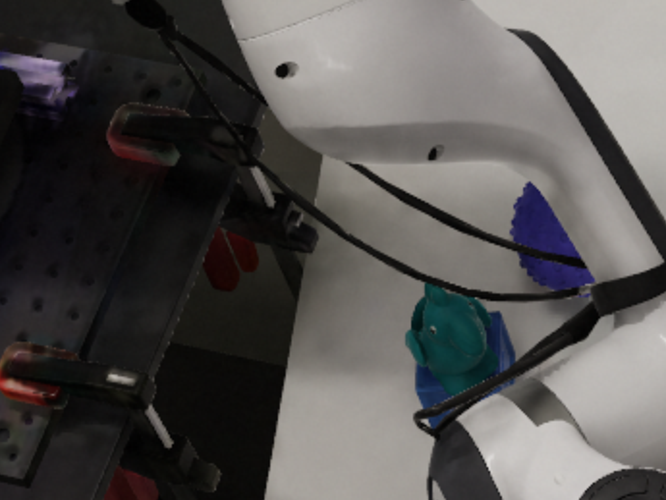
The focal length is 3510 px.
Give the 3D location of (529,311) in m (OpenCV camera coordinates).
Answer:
(0.126, 0.040, 2.248)

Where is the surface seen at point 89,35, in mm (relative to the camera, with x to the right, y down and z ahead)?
(-160, -141, 2314)

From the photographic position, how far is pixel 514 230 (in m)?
2.213

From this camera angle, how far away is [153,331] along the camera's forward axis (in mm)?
2180

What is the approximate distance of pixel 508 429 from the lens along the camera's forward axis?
1.717 m

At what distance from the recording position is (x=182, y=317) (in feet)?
10.503

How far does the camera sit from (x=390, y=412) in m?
2.233

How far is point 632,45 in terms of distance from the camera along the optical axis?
7.666 feet

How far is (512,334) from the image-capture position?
224.2 centimetres

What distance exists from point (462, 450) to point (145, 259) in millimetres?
530

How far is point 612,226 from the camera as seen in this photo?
173.4 centimetres

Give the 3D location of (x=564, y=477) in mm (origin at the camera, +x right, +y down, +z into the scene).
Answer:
(111, 109, 1680)

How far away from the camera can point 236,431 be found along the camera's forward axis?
9.479ft
